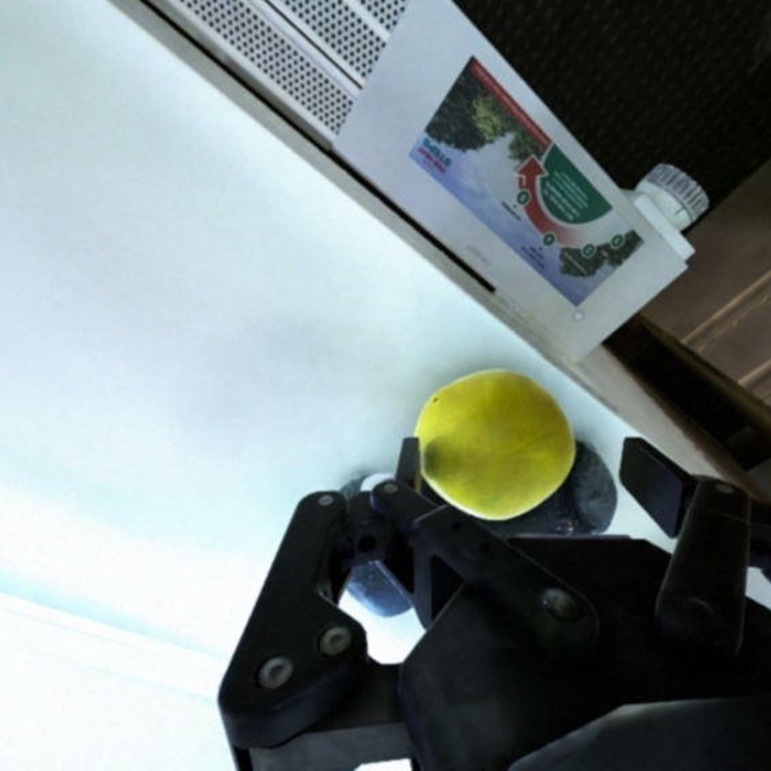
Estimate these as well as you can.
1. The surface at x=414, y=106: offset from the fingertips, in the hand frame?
Left: 5.5 cm / up: 19.6 cm / forward: 15.8 cm.
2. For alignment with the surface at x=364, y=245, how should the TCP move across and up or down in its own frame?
Left: 6.9 cm / up: 8.8 cm.
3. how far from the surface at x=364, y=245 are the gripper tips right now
11.3 cm.
